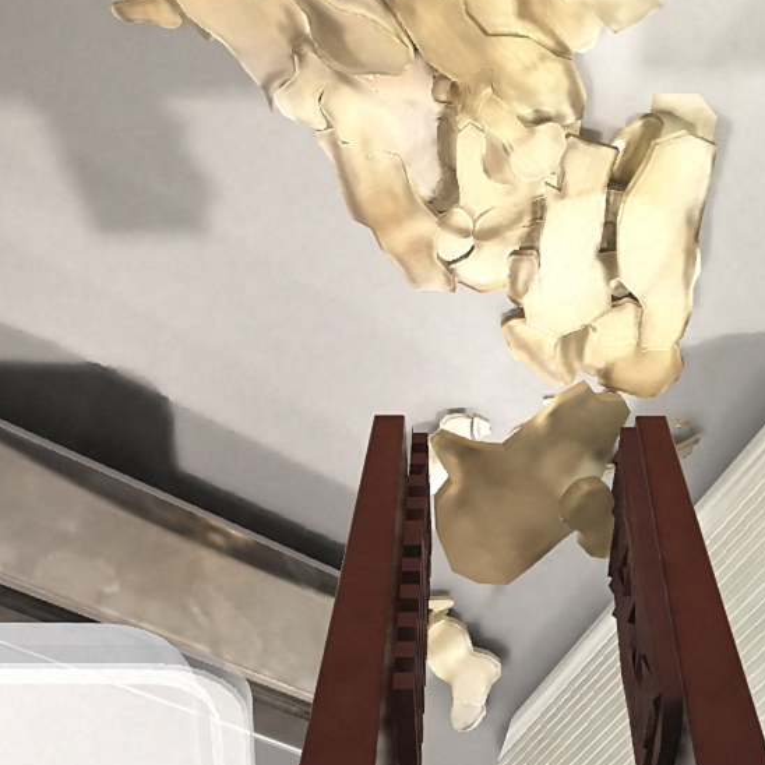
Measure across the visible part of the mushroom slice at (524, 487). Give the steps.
Physical size ≈ 2.3 cm
Opposite edges: (434, 511), (605, 466)
Apparent size = √((605 − 434)² + (511 − 466)²) = 177 px
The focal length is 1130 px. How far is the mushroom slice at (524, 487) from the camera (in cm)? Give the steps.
Depth = focal length × physical size / apparent size = 1130 × 2.3 / 177 = 14.7 cm
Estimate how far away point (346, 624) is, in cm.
11.6
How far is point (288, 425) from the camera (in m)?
0.35
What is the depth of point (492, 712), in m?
0.45
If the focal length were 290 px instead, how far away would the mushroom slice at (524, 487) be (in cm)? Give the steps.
Depth = focal length × physical size / apparent size = 290 × 2.3 / 177 = 3.8 cm
